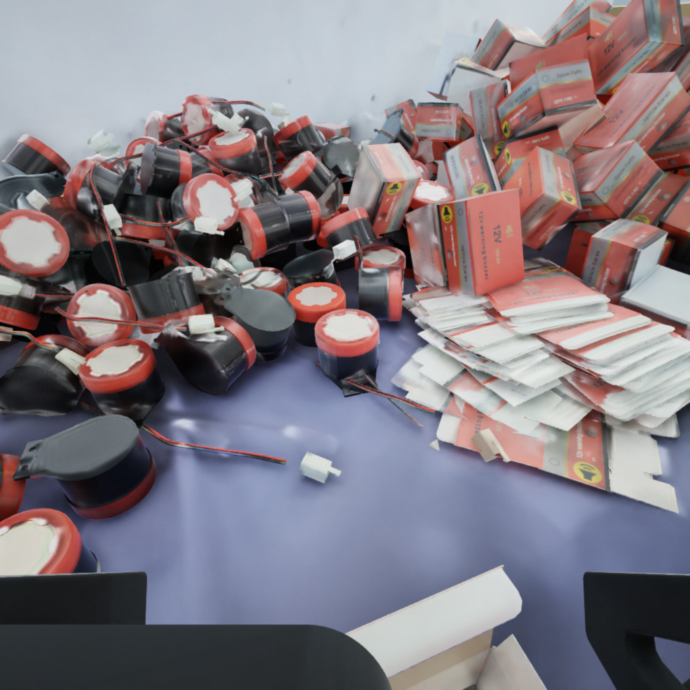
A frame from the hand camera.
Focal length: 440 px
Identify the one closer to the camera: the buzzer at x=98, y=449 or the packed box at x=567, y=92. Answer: the buzzer
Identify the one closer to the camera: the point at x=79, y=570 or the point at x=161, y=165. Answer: the point at x=79, y=570
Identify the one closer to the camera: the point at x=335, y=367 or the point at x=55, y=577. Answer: the point at x=55, y=577
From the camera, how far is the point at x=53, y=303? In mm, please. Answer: about 375 mm
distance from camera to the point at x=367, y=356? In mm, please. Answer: about 348 mm
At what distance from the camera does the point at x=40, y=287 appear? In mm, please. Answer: about 346 mm
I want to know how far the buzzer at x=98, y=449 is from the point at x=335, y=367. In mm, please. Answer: about 170 mm
